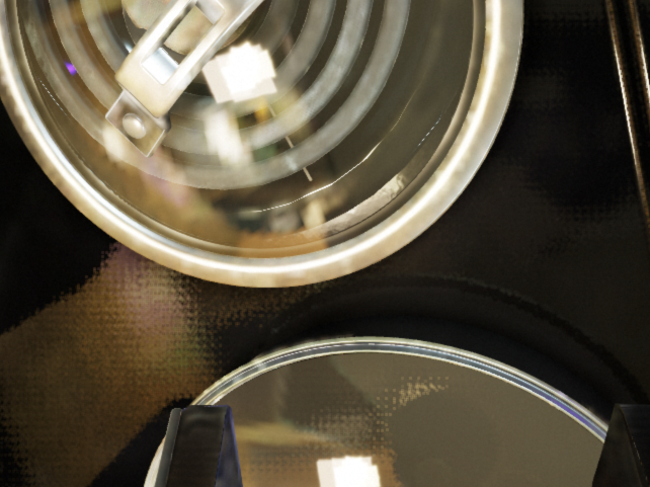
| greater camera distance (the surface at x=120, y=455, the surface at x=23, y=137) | surface at x=120, y=455 |
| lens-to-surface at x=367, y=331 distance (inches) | 10.5 |
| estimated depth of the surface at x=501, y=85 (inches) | 9.0 |
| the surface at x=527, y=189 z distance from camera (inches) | 9.9 |
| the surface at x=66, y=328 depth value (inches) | 12.7 |
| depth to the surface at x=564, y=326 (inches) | 10.3 |
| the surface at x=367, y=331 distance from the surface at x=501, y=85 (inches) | 3.7 |
